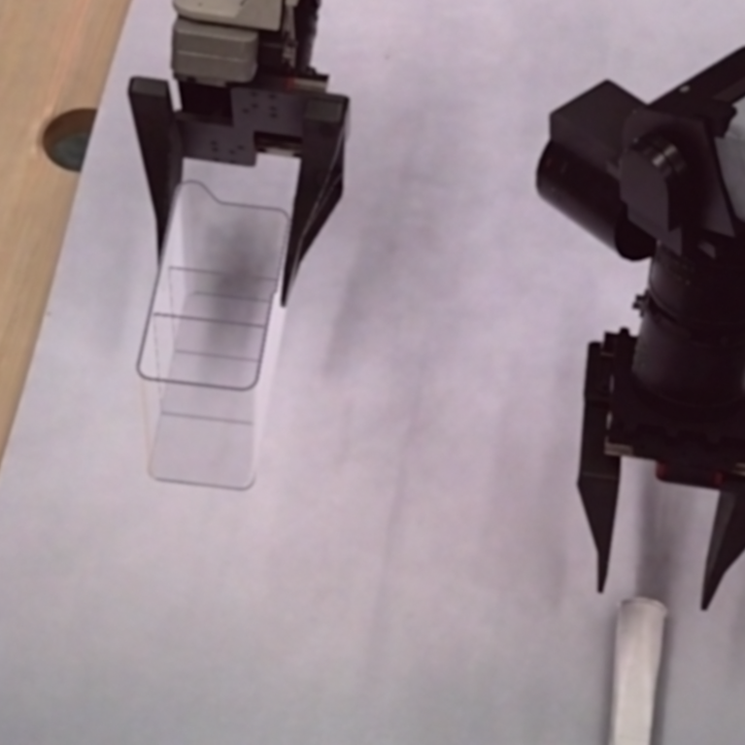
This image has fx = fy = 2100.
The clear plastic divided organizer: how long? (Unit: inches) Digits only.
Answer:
6.0
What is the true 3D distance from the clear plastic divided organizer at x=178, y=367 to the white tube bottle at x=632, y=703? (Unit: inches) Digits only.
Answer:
11.5
